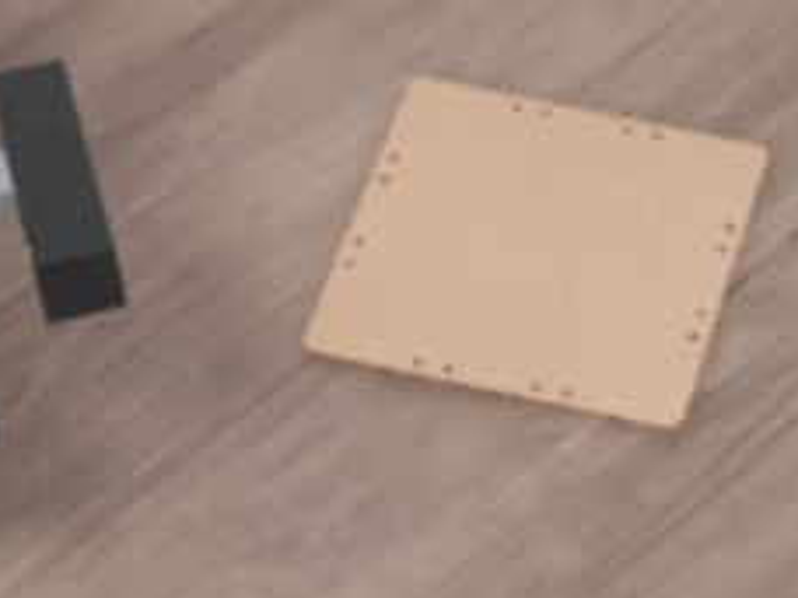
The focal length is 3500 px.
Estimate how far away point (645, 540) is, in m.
1.278
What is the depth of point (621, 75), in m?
1.419
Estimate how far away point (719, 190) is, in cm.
137.8
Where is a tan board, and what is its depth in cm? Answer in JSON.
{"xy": [544, 201], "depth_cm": 137.3}
